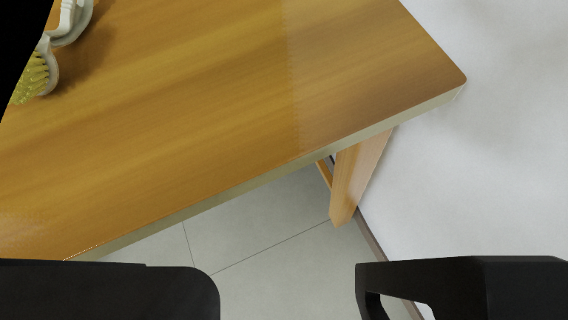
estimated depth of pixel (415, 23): 0.30 m
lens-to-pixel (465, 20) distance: 0.25 m
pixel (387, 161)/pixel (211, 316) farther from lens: pixel (387, 161)
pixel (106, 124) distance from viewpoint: 0.30 m
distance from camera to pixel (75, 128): 0.30 m
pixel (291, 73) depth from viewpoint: 0.30 m
